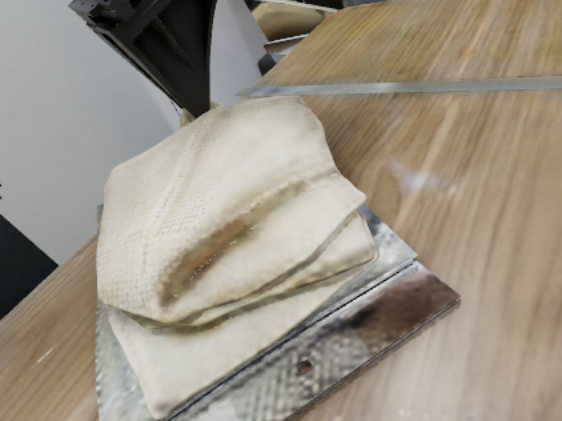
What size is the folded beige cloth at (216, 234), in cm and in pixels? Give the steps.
Real span ≈ 12.5 cm
Edge pixels: (105, 310), (331, 157)
Span in the image = √((331 - 105)² + (310 - 157)²) = 273 px
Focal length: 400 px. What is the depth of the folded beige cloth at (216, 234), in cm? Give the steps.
Distance from the camera = focal length × real span / span in the image = 400 × 12.5 / 273 = 18.3 cm
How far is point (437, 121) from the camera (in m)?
0.270
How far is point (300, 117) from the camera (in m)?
0.247
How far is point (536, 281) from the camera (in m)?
0.165
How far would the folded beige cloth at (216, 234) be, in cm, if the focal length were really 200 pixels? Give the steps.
Distance from the camera = focal length × real span / span in the image = 200 × 12.5 / 273 = 9.2 cm
